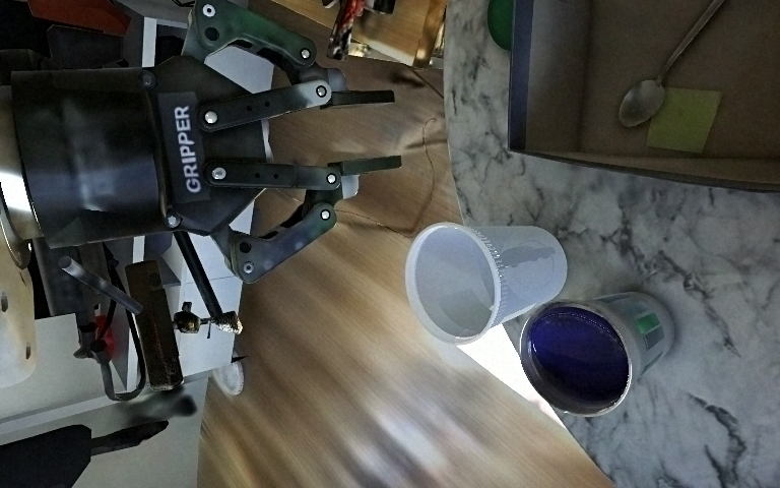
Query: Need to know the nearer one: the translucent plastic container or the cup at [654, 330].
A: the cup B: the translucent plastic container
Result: A
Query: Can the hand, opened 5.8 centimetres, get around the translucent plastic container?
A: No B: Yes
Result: A
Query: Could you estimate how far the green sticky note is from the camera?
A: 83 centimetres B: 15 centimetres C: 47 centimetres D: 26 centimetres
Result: C
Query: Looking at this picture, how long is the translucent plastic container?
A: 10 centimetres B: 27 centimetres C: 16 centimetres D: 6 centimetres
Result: C
